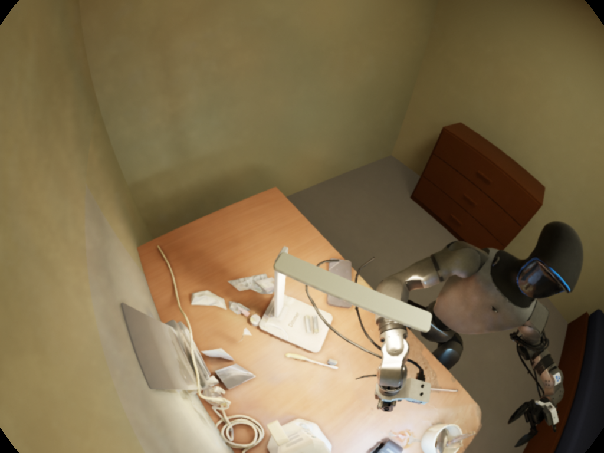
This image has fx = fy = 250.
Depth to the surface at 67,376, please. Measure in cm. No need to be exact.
Around 12 cm.
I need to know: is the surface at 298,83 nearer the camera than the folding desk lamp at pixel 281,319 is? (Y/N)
N.
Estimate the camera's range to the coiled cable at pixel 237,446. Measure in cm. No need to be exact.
Around 43 cm.
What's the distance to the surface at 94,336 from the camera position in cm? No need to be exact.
Around 22 cm.
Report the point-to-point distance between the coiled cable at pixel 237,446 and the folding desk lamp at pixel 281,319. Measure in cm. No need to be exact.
Around 37 cm.
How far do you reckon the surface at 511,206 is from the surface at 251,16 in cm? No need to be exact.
Around 210 cm.
